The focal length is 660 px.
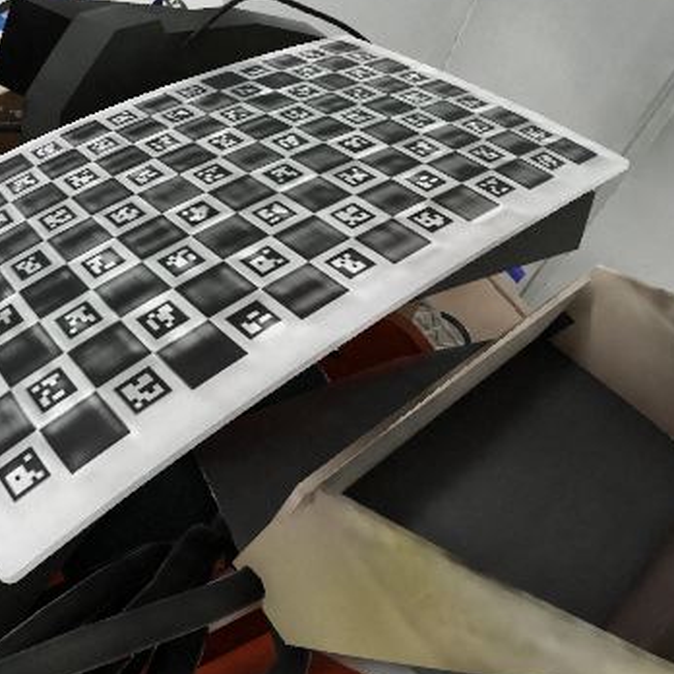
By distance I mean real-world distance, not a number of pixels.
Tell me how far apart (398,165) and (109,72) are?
0.187 meters

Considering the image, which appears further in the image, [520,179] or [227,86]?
[227,86]

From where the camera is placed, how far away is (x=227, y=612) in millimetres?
173

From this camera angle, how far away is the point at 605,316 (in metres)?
0.243

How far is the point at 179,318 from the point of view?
0.193 metres

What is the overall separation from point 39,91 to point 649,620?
1.247 ft

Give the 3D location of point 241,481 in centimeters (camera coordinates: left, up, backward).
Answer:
(3.7, -5.3, -23.9)

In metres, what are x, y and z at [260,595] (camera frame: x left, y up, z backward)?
(0.024, -0.075, -0.182)

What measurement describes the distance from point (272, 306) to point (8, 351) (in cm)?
8.2

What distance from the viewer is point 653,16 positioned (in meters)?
0.854

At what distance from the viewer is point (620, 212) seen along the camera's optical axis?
105.8cm

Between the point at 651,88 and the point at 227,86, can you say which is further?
the point at 651,88

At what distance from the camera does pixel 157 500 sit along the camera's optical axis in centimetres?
26.7

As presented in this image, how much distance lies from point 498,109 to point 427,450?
181 mm

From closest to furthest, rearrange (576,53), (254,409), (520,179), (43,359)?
(43,359)
(520,179)
(254,409)
(576,53)

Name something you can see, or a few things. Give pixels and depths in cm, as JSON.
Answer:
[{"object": "checkered calibration board", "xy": [43, 305], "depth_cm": 19.8}]

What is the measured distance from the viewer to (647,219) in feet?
3.333

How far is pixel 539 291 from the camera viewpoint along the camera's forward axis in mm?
1295
